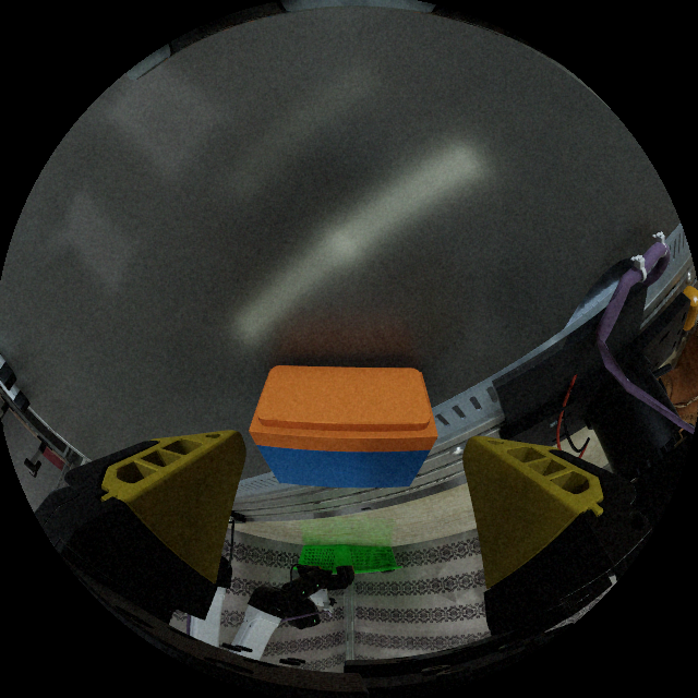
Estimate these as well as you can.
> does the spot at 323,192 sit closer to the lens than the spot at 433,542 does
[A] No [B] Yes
B
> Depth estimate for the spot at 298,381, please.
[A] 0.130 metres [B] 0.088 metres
B
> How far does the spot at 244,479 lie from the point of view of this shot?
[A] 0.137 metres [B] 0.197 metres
B
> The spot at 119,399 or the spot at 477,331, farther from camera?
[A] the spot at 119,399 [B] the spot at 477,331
A
